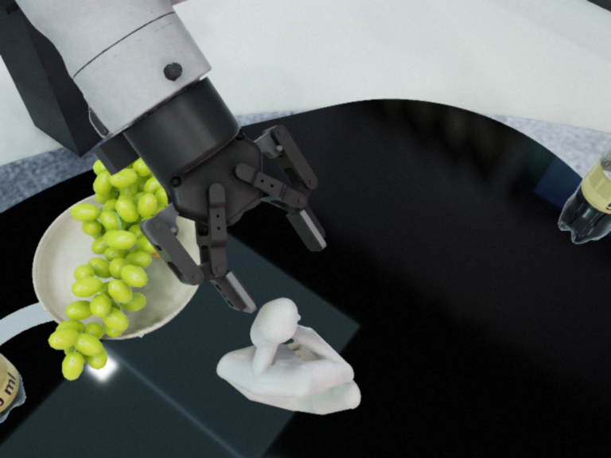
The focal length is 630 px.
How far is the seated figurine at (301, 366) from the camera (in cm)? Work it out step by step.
Real size: about 7.6 cm
Edges: (271, 405), (323, 339)
Size in the image = sqrt((323 - 271)^2 + (405 - 339)^2) = 84 px
Distance = focal length * real size / size in the image = 630 * 7.6 / 84 = 57.0 cm
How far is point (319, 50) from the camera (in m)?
1.509
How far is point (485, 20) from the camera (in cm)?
159.5
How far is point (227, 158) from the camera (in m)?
0.476
